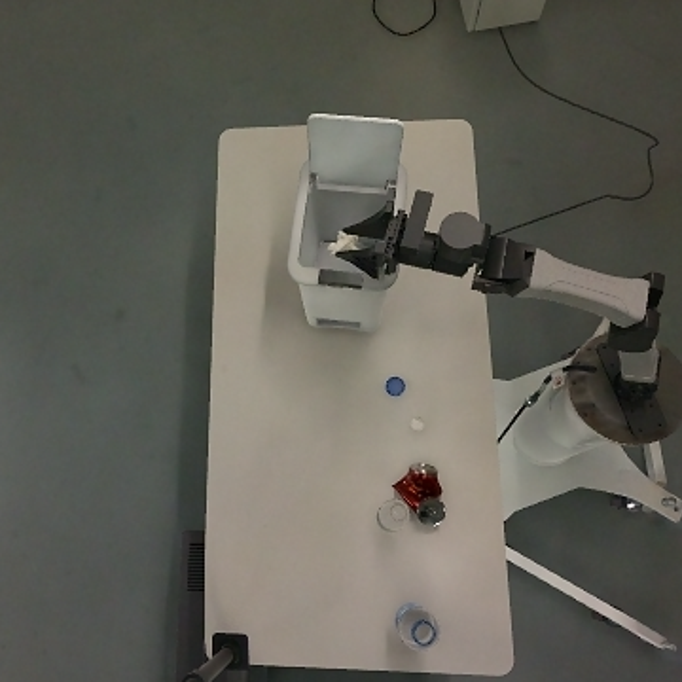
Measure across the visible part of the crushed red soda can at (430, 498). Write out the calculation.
Physical span ≈ 11.1 cm
Opposite edges: (409, 471), (445, 517)
Span in the image = √((445 - 409)² + (517 - 471)²) = 58 px
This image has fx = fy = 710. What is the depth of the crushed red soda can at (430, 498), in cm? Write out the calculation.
Depth = focal length × physical span / span in the image = 710 × 11.1 / 58 = 135.9 cm
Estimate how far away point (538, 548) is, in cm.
208.8
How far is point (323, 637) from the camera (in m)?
1.387
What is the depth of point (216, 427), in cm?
152.5
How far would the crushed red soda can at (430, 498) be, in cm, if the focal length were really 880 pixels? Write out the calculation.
Depth = focal length × physical span / span in the image = 880 × 11.1 / 58 = 168.4 cm
